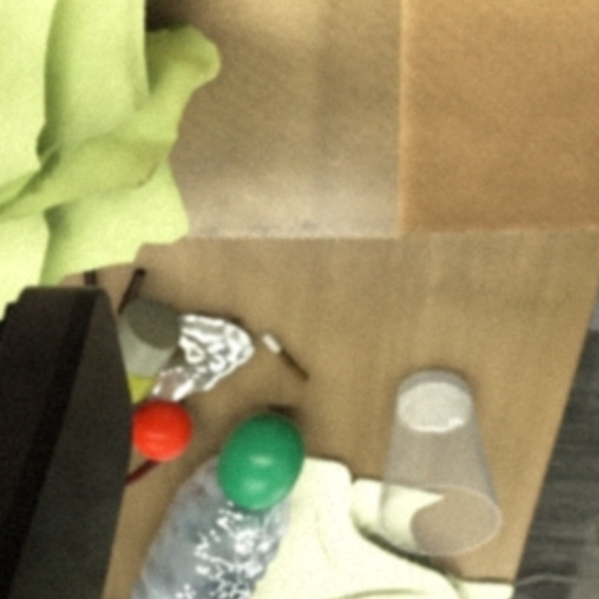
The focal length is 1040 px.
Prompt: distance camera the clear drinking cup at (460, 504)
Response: 76.7 centimeters

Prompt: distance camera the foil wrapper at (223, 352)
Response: 76.0 centimeters

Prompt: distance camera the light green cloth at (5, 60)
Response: 22.4 centimeters

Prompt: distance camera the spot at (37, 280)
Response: 22.0 centimeters

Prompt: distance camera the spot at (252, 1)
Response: 27.2 centimeters

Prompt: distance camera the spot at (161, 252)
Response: 71.0 centimeters

